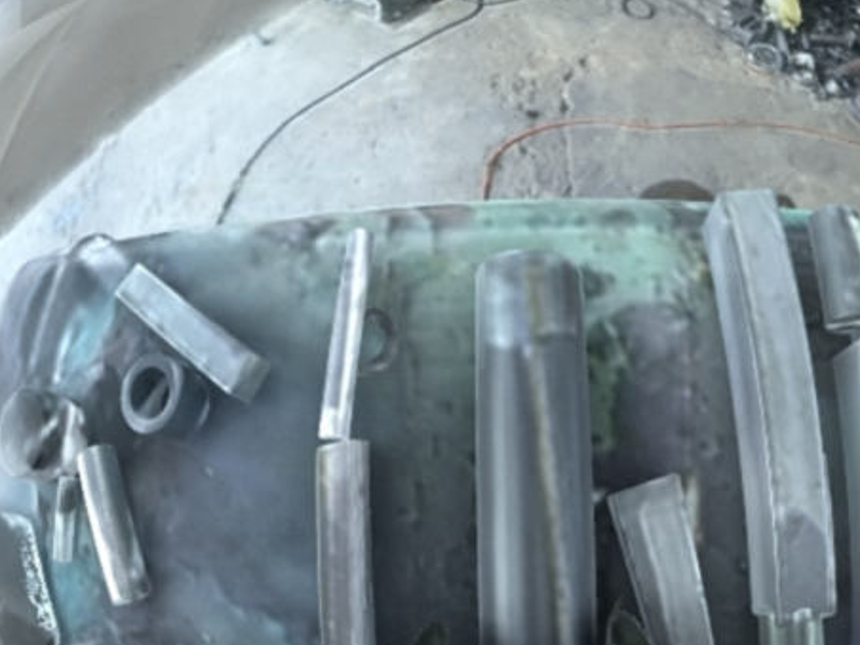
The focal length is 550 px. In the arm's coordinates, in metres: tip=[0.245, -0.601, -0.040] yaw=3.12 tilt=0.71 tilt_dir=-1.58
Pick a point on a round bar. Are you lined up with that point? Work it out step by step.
Round bar: at (556, 514)
Where the gripper would land, going straight down: (529, 622)
Gap right in the picture ≈ 0.006 m
Gap up in the picture ≈ 0.023 m
Picture right, in the arm's axes = (cos(yaw), sin(yaw)) = (cos(3.12), sin(3.12)) = (-1.000, 0.022)
Picture up, in the arm's axes = (-sin(yaw), cos(yaw)) = (-0.022, -1.000)
Move = gap right × picture right + gap up × picture up = 0.006 × (-1.000, 0.022) + 0.023 × (-0.022, -1.000) = (-0.007, -0.023) m
Target = tip + move = (0.245, -0.601) + (-0.007, -0.023) = (0.238, -0.624) m
Distance to move = √((-0.007)² + (-0.023)²) = 0.024 m
Lined up (within 0.02 m)? 0.024 ≥ 0.02, so no
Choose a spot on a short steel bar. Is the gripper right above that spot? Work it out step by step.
Short steel bar: at (231, 368)
Where the gripper would land, going straight down: (529, 622)
Gap right in the picture ≈ -0.065 m
Gap up in the picture ≈ 0.054 m
Picture right, in the arm's axes = (cos(yaw), sin(yaw)) = (cos(3.12), sin(3.12)) = (-1.000, 0.022)
Picture up, in the arm's axes = (-sin(yaw), cos(yaw)) = (-0.022, -1.000)
Move = gap right × picture right + gap up × picture up = -0.065 × (-1.000, 0.022) + 0.054 × (-0.022, -1.000) = (0.064, -0.055) m
Target = tip + move = (0.245, -0.601) + (0.064, -0.055) = (0.309, -0.656) m
Distance to move = √(0.064² + (-0.055)²) = 0.084 m
Lined up (within 0.02 m)? 0.084 ≥ 0.02, so no
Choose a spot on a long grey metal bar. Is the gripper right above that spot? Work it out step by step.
Long grey metal bar: at (773, 457)
Where the gripper would land, going straight down: (529, 622)
Gap right in the picture ≈ 0.047 m
Gap up in the picture ≈ 0.032 m
Picture right, in the arm's axes = (cos(yaw), sin(yaw)) = (cos(3.12), sin(3.12)) = (-1.000, 0.022)
Picture up, in the arm's axes = (-sin(yaw), cos(yaw)) = (-0.022, -1.000)
Move = gap right × picture right + gap up × picture up = 0.047 × (-1.000, 0.022) + 0.032 × (-0.022, -1.000) = (-0.048, -0.031) m
Target = tip + move = (0.245, -0.601) + (-0.048, -0.031) = (0.197, -0.632) m
Distance to move = √((-0.048)² + (-0.031)²) = 0.057 m
Lined up (within 0.02 m)? 0.057 ≥ 0.02, so no
